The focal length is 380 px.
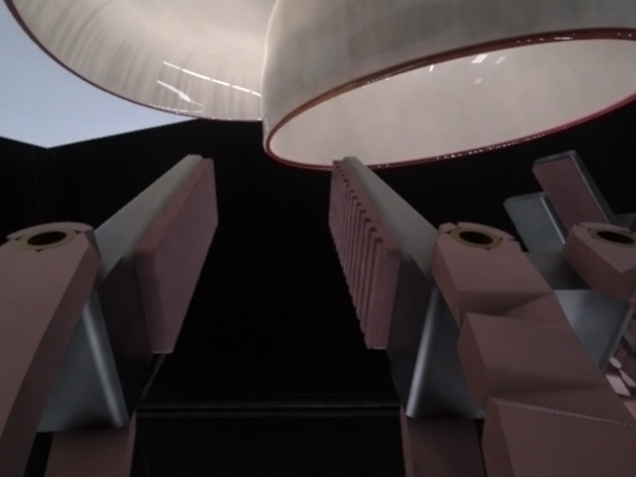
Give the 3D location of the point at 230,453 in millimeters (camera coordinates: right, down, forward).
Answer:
(-270, 664, 1148)

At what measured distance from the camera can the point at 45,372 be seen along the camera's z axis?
1.10 inches

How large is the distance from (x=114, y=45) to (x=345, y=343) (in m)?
1.023

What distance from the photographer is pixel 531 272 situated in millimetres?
41

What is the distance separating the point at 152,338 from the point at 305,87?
0.064m

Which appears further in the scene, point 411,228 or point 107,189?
point 107,189

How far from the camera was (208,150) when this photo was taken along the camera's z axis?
1.275m

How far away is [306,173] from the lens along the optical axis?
3.844 ft

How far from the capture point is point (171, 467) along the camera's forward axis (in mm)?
1180

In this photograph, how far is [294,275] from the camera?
1139 millimetres

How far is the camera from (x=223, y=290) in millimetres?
1192

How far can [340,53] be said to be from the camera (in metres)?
0.083

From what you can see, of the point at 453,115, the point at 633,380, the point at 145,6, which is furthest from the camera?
the point at 633,380

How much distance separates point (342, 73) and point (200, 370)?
1240 millimetres

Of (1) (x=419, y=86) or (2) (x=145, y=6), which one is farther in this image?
(1) (x=419, y=86)

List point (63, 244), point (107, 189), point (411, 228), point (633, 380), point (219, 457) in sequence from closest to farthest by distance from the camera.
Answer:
point (63, 244) < point (411, 228) < point (633, 380) < point (219, 457) < point (107, 189)

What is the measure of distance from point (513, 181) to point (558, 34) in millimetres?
1065

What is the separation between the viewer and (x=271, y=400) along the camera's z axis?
95.1 centimetres

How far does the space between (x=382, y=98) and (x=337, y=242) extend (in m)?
0.107

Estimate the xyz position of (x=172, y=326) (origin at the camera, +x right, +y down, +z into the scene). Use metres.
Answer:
(-0.025, 0.015, 0.063)

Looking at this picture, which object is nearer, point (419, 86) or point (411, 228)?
point (411, 228)

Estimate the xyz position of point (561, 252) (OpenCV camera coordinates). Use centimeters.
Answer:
(3.4, 0.2, 5.5)

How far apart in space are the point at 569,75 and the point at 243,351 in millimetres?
1135
